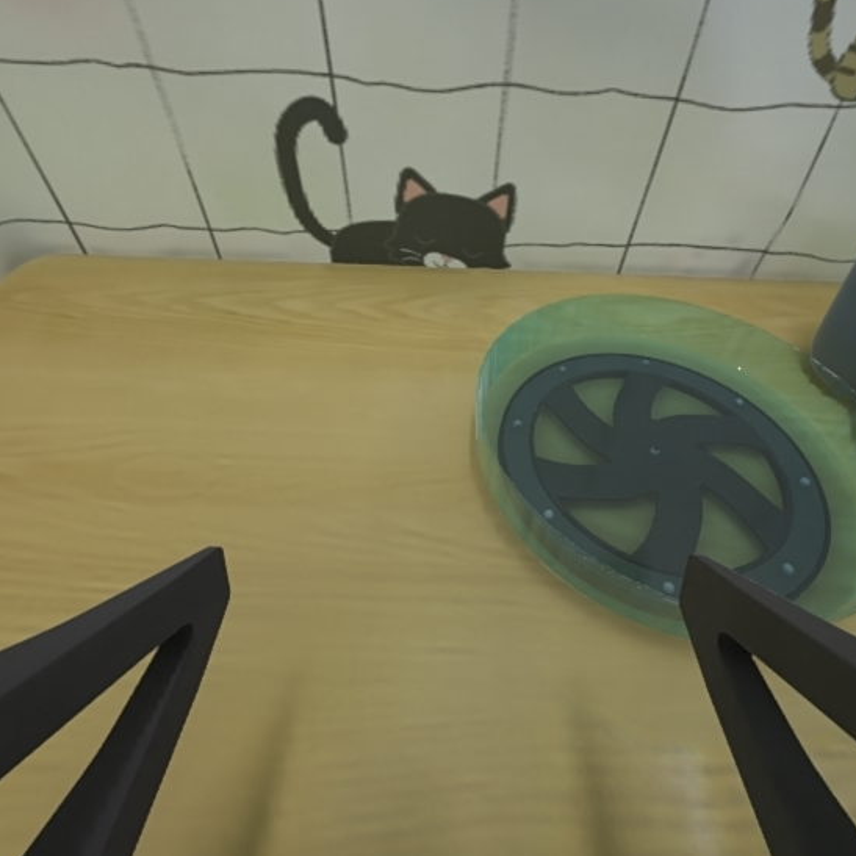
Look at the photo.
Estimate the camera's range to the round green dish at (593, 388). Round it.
~30cm
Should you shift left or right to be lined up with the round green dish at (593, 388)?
right
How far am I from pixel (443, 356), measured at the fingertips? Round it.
~24cm
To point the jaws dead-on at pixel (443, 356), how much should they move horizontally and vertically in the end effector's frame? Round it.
left: 1cm, down: 3cm
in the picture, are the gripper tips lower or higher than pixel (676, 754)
higher
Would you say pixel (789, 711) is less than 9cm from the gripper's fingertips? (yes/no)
no
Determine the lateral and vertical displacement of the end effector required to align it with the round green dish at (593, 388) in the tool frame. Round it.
right: 9cm, down: 4cm
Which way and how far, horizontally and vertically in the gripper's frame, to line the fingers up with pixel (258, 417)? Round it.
left: 12cm, down: 5cm
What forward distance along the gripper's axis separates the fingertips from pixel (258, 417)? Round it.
~18cm
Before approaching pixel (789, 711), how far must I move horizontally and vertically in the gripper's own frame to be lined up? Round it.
right: 13cm, down: 11cm
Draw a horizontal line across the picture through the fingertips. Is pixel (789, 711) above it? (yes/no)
no
